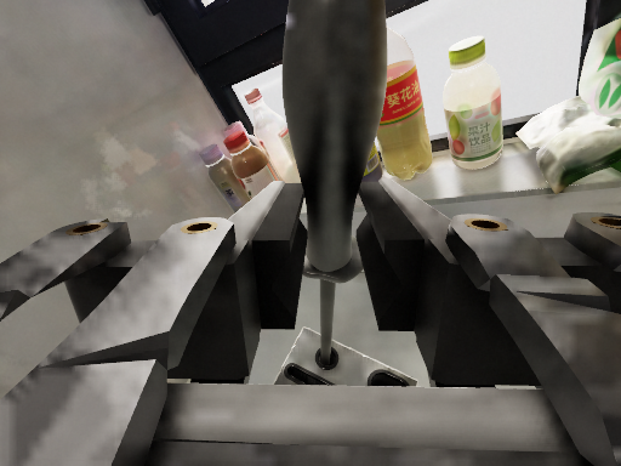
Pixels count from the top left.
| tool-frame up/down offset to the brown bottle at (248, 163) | down: 1.7 inches |
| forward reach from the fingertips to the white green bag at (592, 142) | 10.0 inches |
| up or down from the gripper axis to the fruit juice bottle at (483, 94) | up |
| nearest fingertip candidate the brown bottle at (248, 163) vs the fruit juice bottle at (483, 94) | the fruit juice bottle |
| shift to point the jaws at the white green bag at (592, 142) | right: 11.6 inches, up: 0.2 inches |
